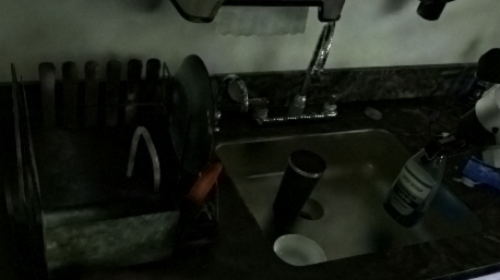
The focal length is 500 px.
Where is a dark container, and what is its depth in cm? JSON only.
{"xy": [297, 189], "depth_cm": 117.5}
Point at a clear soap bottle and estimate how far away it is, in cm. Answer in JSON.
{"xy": [419, 179], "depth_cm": 114.7}
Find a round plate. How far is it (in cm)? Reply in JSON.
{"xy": [191, 71], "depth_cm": 84.1}
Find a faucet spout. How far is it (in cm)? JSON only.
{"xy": [317, 64], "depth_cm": 105.9}
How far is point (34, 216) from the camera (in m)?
0.851
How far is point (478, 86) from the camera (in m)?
1.462
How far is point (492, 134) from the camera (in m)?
0.978
